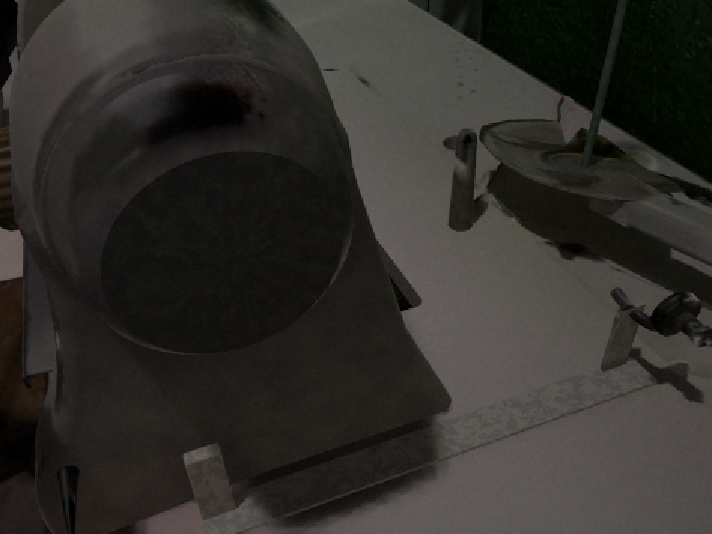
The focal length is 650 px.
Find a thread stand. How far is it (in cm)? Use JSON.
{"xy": [607, 169], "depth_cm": 39.9}
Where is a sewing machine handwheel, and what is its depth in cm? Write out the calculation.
Location: (253, 188)
Edge pixels: (68, 274), (336, 140)
Size in the image = √((336 - 68)² + (274 - 140)²) = 300 px
Actual size ≈ 7.5 cm
Distance from the camera = focal length · actual size / size in the image = 650 · 7.5 / 300 = 16.2 cm
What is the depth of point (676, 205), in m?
0.34
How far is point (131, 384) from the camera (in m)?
0.24
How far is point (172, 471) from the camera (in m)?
0.27
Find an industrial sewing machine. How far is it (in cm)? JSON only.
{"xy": [79, 2], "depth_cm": 19.3}
